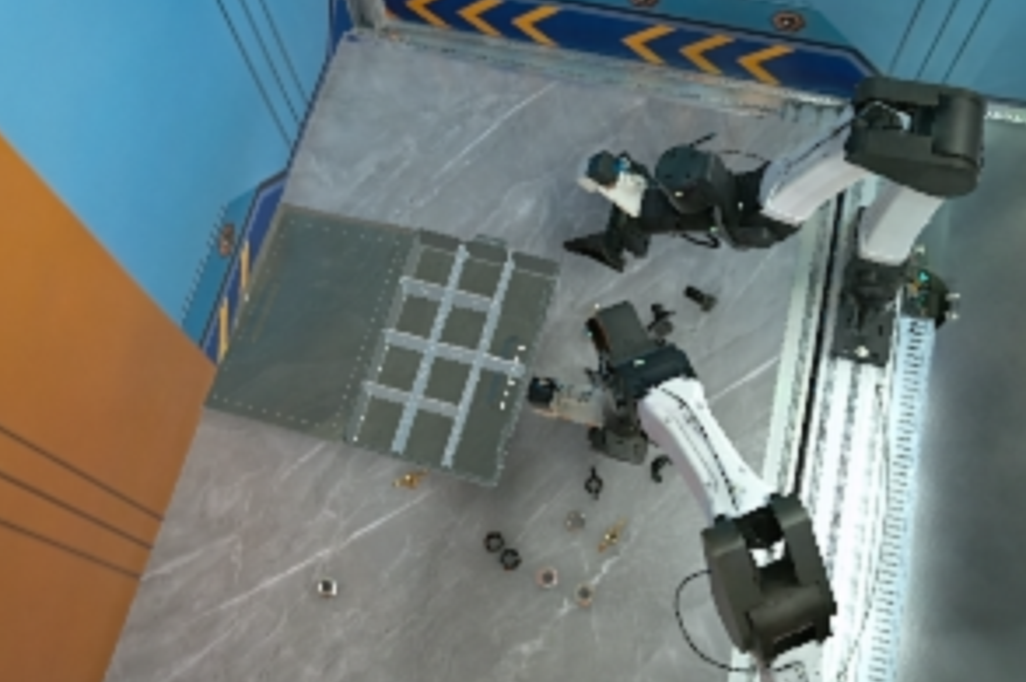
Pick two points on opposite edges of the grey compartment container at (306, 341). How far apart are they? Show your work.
Physical size ≈ 30.0 cm
Edge pixels: (351, 447), (410, 228)
Size in pixels = sqrt((410 - 351)^2 + (447 - 228)^2) = 227 px
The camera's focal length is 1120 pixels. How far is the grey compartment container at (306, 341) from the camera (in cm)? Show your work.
Distance from the camera = focal length * physical size / size in pixels = 1120 * 30.0 / 227 = 148.0 cm
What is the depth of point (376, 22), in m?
1.673
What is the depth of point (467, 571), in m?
1.327
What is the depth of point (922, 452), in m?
1.353
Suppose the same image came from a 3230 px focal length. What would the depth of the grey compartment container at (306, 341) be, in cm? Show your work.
Distance from the camera = focal length * physical size / size in pixels = 3230 * 30.0 / 227 = 426.9 cm
